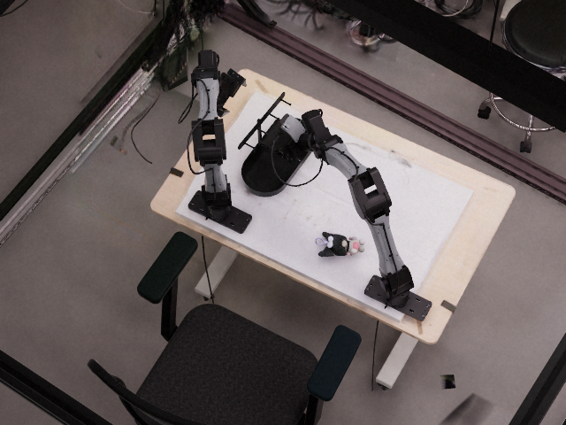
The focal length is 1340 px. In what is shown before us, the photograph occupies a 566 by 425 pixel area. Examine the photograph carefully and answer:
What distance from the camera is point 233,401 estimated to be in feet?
13.46

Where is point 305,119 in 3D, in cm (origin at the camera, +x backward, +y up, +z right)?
(-398.1, 27.6, 6.7)

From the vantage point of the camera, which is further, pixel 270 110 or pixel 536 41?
pixel 536 41

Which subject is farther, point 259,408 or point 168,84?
point 168,84

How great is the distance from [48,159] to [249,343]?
1246 millimetres

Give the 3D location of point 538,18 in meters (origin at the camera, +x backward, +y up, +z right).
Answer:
(-4.636, 0.669, 0.880)

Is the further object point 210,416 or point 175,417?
point 210,416

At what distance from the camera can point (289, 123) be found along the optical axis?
159.79 inches

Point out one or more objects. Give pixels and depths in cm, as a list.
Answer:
- office chair [195,377]: 414.4 cm
- black oval tray [264,182]: 423.2 cm
- plush toy [340,247]: 407.5 cm

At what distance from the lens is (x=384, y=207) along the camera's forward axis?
3.80 m

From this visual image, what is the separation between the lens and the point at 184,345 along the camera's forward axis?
4195 millimetres

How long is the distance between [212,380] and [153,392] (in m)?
0.18

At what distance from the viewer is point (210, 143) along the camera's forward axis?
3.83 meters

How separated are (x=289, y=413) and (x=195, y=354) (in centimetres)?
35.3

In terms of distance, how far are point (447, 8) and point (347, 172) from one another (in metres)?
1.67

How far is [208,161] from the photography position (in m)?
3.88

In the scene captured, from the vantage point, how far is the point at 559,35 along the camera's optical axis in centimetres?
459.9

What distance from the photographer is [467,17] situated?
5.27 meters
